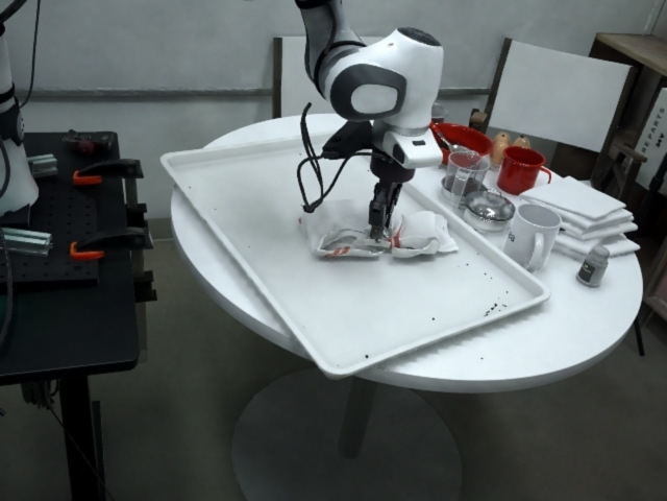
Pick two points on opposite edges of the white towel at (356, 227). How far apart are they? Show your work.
Physical span ≈ 28.2 cm
Edges: (299, 227), (447, 229)
Span in pixels = √((447 − 299)² + (229 − 227)²) = 148 px
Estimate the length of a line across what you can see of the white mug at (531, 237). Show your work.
Physical span ≈ 7.9 cm
Edges: (509, 228), (552, 245)
Span in pixels = √((552 − 509)² + (245 − 228)²) = 46 px
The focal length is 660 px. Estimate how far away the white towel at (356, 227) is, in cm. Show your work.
Depth = focal length × physical span / span in pixels = 660 × 28.2 / 148 = 125.8 cm
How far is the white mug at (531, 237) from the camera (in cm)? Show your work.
Depth = focal length × physical span / span in pixels = 660 × 7.9 / 46 = 113.3 cm
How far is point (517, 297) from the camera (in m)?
1.10
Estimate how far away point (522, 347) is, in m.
1.01
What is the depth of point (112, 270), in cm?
89.4
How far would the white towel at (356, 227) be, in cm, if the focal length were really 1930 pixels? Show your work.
Depth = focal length × physical span / span in pixels = 1930 × 28.2 / 148 = 367.7 cm
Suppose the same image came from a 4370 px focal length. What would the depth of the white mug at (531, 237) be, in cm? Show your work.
Depth = focal length × physical span / span in pixels = 4370 × 7.9 / 46 = 750.5 cm
